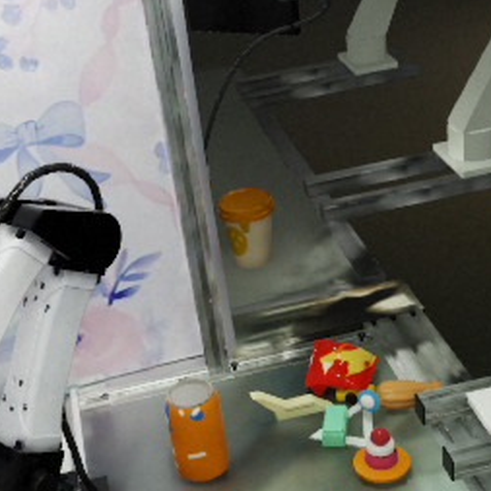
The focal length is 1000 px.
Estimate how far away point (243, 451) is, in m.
1.242
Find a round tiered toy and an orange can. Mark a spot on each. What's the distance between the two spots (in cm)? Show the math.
Round tiered toy: at (383, 455), depth ~ 114.2 cm
Orange can: at (195, 458), depth ~ 117.6 cm
Offset in the image plane ~ 21.6 cm
Depth offset = 117.6 - 114.2 = 3.4 cm
Straight-line distance = sqrt(offset in the image plane**2 + depth offset**2) = sqrt(21.6**2 + 3.4**2) = 21.9 cm
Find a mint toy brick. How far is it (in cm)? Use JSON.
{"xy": [334, 427], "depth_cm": 121.4}
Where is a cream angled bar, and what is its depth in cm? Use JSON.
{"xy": [295, 404], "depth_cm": 127.4}
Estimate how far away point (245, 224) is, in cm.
158.2
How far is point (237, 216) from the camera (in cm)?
157.6
